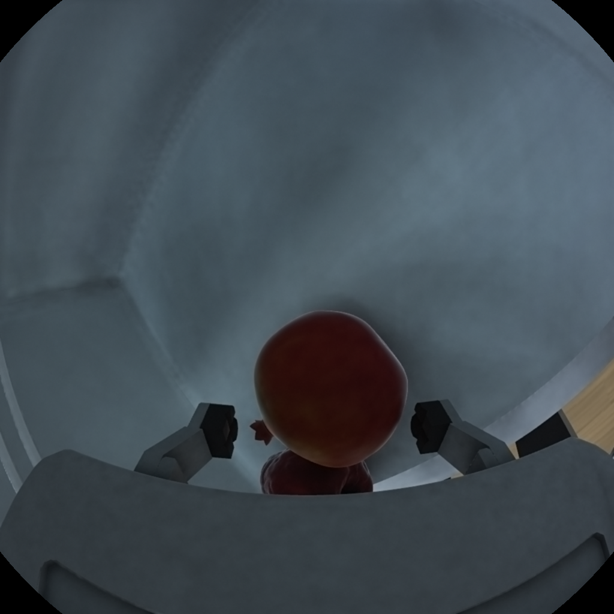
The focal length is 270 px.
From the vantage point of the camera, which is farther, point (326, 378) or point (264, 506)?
point (326, 378)

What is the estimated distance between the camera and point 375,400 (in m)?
0.09

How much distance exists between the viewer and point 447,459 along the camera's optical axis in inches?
3.54

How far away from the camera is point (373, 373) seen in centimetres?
9.6

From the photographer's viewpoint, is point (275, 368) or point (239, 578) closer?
point (239, 578)

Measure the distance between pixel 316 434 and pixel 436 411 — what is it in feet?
0.16

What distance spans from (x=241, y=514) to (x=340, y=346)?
0.07 m

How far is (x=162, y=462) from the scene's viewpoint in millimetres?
69

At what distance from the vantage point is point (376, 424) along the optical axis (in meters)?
0.09

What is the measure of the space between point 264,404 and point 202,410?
26mm

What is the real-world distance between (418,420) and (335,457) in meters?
0.04

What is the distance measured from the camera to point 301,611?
28mm

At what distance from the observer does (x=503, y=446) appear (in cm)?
7.1

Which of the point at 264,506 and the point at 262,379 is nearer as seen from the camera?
the point at 264,506

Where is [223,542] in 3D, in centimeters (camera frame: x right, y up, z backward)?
(-1.9, -5.3, -4.2)

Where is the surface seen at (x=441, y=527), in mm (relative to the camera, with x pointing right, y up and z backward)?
(32, -52, -43)

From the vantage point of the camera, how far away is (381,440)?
96 mm

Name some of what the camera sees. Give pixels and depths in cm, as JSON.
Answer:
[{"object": "pomegranate", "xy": [309, 366], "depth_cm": 9.6}]
